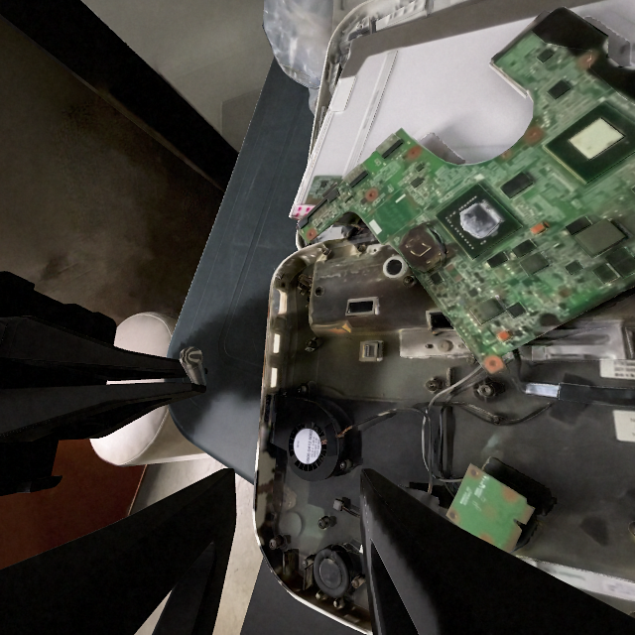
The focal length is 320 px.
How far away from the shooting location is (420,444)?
17.7 cm

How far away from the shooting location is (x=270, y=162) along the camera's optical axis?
12.48 inches

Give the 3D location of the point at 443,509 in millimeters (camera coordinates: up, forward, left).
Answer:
(-99, 164, -64)

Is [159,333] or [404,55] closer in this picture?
[404,55]

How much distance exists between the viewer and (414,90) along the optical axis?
0.20 meters

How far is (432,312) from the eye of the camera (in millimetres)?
174

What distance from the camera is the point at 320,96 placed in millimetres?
253

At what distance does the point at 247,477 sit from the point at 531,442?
0.603ft

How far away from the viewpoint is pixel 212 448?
25.8cm

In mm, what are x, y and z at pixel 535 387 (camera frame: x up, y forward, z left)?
(-34, 154, -105)

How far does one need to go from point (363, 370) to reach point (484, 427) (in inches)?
2.86

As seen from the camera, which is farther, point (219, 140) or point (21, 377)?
point (219, 140)

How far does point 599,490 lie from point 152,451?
0.89m

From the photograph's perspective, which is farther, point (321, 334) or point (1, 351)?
point (321, 334)

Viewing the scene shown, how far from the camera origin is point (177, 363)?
152mm

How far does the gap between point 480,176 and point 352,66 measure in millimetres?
151

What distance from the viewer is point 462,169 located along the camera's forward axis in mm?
164
